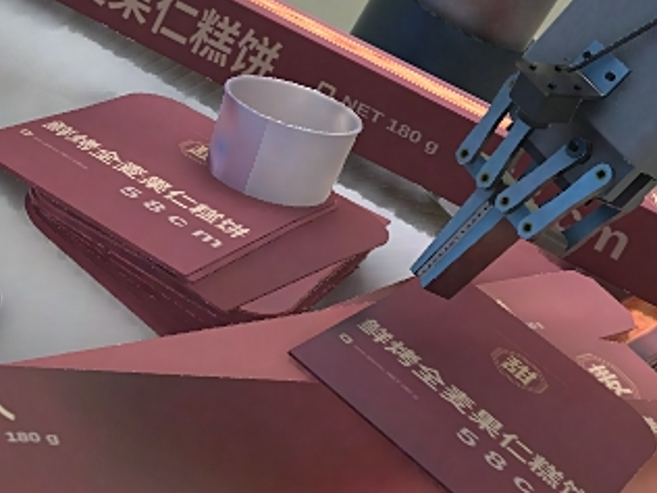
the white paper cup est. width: 80 mm
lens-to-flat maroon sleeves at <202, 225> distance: 686 mm
